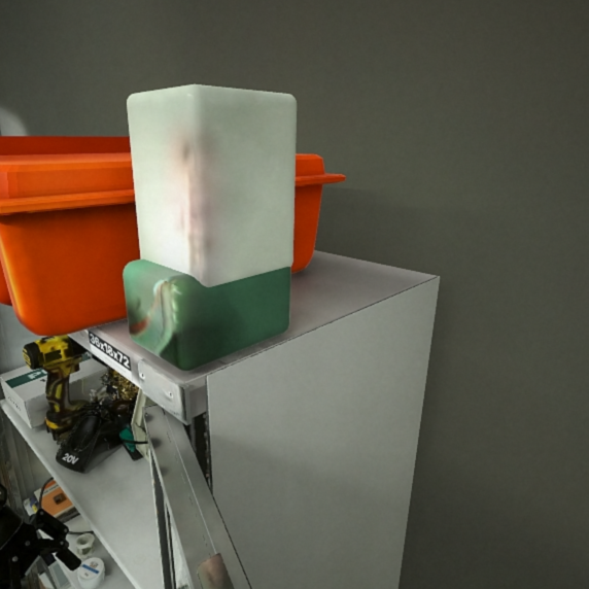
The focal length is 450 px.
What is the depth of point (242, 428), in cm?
41.0
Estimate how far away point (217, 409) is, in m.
0.382
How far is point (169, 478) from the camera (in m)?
0.303
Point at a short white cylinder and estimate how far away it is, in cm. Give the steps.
Position in the image: (92, 569)
Edge pixels: (88, 559), (94, 587)
Span in pixels = √((94 - 88)² + (587 - 559)²) = 29 px
Actual span ≈ 6.0 cm
Depth = focal length × actual span / span in pixels = 450 × 6.0 / 29 = 93.1 cm
